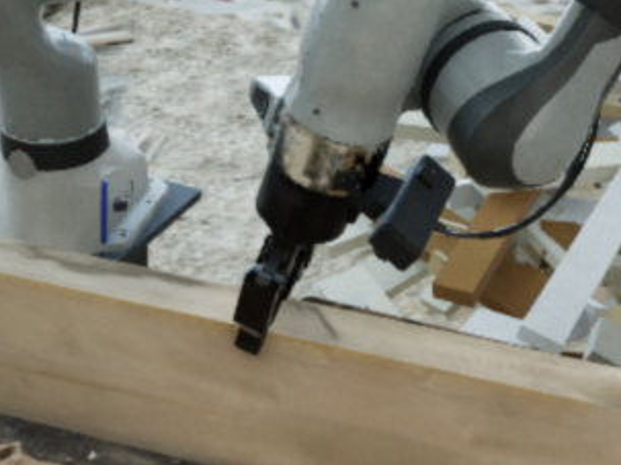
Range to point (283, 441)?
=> 102.2 centimeters
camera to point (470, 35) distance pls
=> 82.7 centimeters
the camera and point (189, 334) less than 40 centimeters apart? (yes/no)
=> no
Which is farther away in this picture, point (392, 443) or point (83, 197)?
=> point (83, 197)
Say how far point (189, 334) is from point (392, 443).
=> 19.0 centimeters
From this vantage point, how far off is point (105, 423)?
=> 107.9 centimeters
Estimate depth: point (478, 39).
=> 82.5 centimeters
